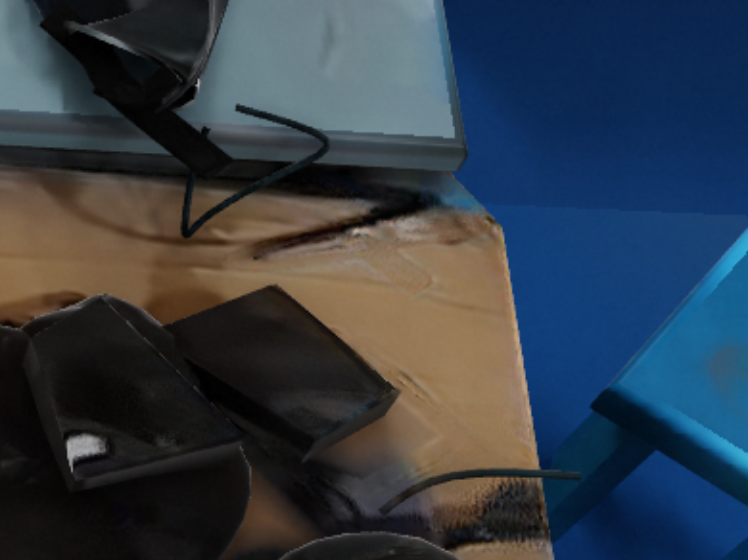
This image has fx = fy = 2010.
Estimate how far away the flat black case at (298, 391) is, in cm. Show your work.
Real span ≈ 11.0 cm
Edge pixels: (205, 310), (350, 435)
Span in pixels = √((350 - 205)² + (435 - 310)²) = 191 px
Distance = focal length × real span / span in pixels = 2010 × 11.0 / 191 = 115.8 cm
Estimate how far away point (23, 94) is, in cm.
117.1
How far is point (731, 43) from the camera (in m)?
2.336
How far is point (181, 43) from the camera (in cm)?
120.0
